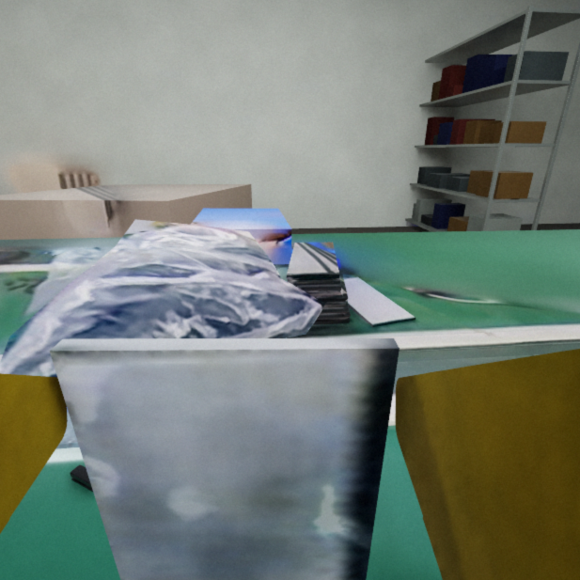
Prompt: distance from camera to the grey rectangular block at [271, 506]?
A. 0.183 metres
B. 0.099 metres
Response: B.

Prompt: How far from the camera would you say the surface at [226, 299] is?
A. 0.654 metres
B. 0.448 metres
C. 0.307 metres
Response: B.

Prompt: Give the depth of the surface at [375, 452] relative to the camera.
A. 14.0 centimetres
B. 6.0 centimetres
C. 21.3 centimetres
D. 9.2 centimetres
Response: D.

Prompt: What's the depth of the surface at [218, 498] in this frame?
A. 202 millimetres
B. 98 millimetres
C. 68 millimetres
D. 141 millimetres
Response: B.

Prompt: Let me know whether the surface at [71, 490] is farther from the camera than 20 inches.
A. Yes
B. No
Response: B.

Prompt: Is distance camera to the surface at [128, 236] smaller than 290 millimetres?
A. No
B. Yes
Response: A.

